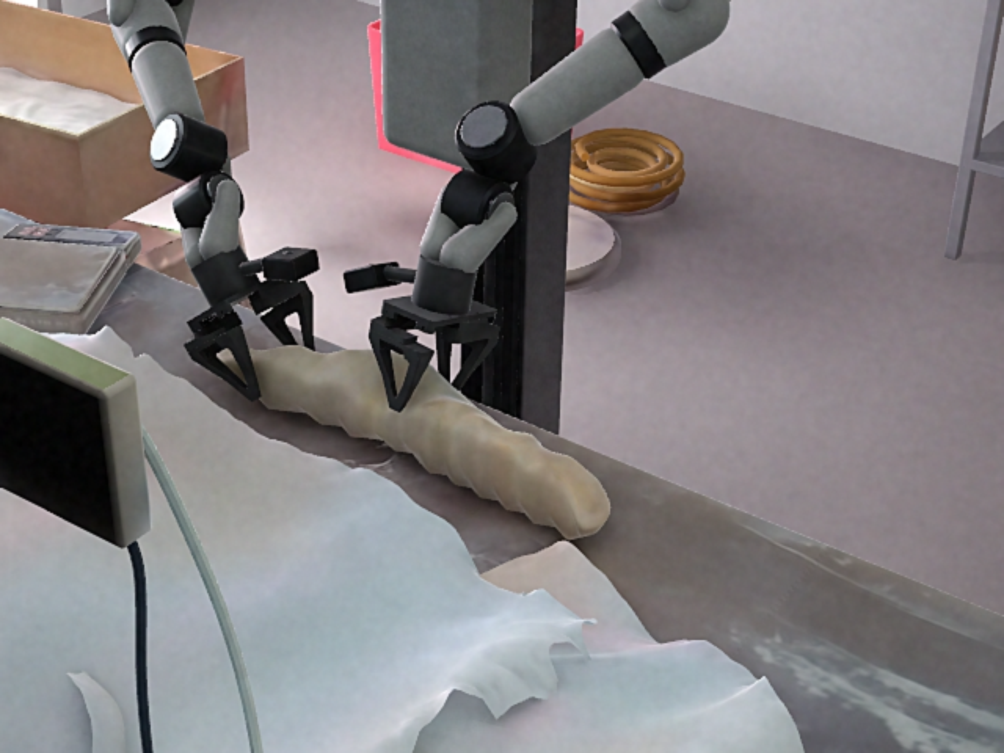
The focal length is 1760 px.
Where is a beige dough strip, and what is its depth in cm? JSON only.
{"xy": [309, 386], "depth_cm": 172.0}
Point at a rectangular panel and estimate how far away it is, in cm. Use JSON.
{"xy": [82, 465], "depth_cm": 78.2}
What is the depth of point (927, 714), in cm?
142.0
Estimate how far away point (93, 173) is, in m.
2.67
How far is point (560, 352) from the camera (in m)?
2.39
